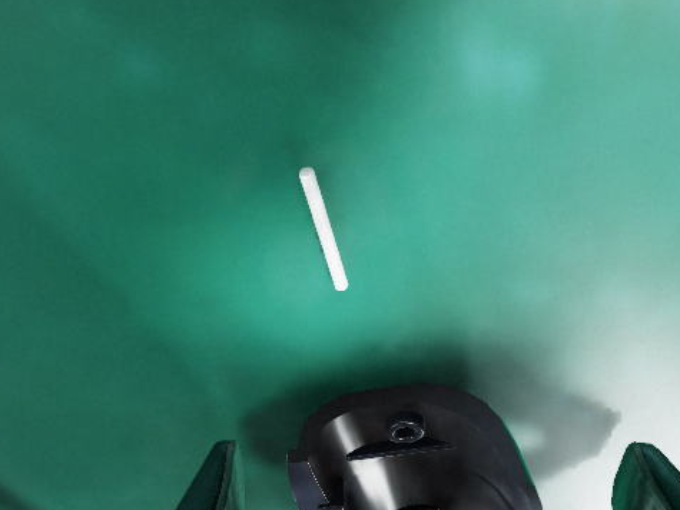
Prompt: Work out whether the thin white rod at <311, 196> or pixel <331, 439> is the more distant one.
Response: pixel <331, 439>

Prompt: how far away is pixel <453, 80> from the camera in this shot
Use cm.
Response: 6.6

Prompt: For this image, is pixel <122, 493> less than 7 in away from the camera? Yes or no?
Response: yes

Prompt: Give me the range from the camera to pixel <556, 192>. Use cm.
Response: 7.7

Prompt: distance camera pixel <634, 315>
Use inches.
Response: 3.7

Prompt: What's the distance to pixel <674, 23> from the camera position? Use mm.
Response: 61

